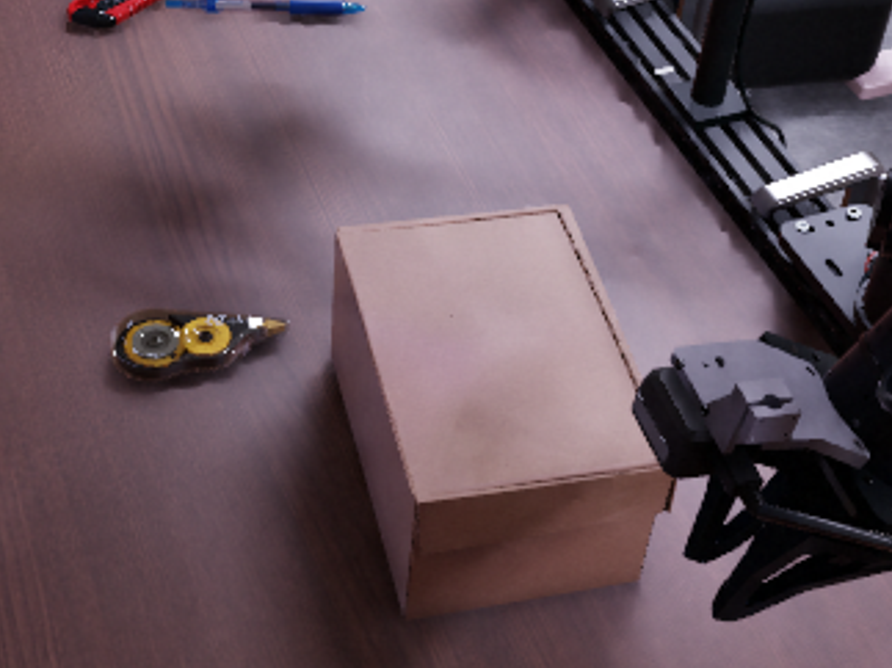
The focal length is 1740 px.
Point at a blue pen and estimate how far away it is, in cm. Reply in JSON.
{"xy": [318, 9], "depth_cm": 128.4}
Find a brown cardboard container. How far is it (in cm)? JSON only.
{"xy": [495, 465], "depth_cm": 85.5}
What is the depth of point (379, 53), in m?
1.263
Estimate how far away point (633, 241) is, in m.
1.134
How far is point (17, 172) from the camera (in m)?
1.134
